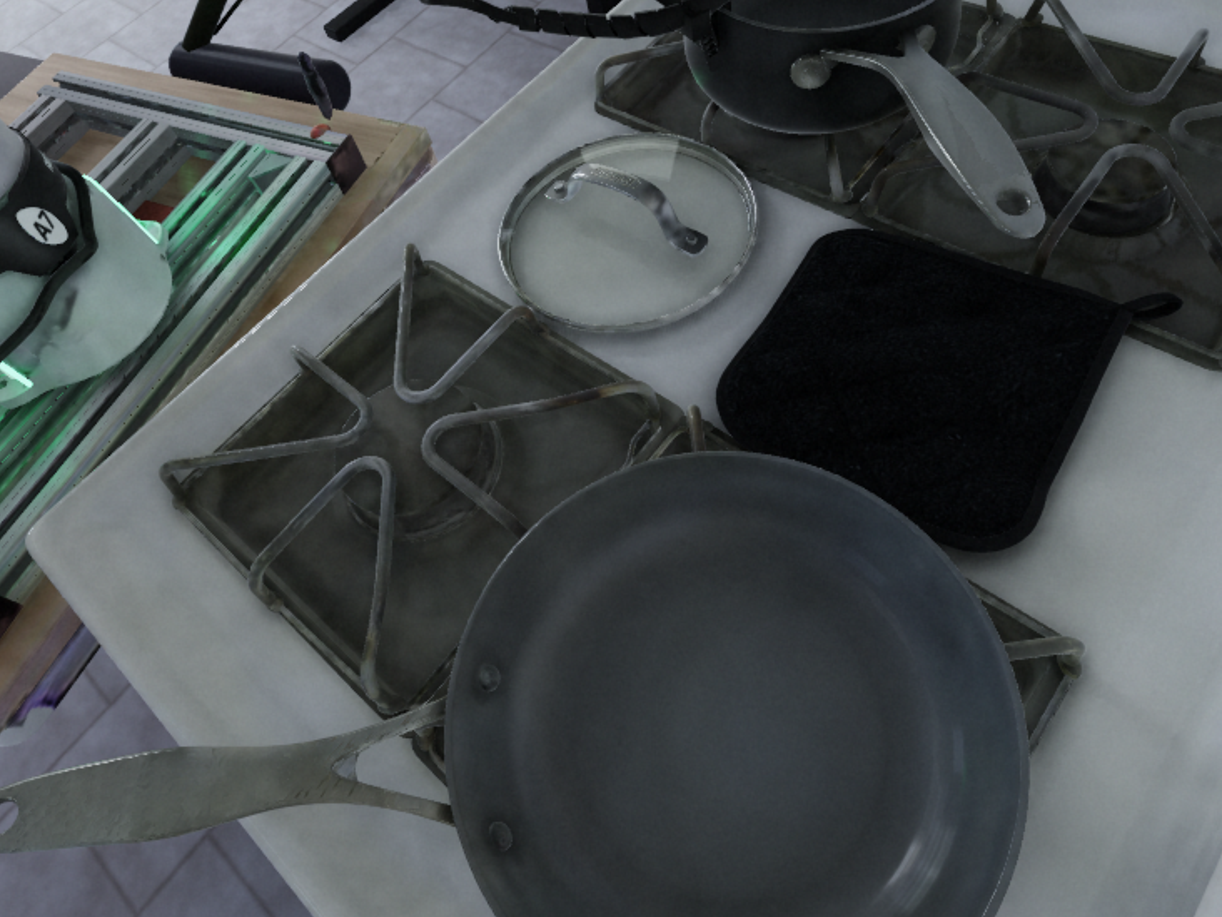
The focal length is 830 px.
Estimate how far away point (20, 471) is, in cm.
65.6
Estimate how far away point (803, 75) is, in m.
0.460
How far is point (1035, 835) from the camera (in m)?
0.334
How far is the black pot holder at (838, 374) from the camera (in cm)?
42.9
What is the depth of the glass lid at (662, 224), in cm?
52.9
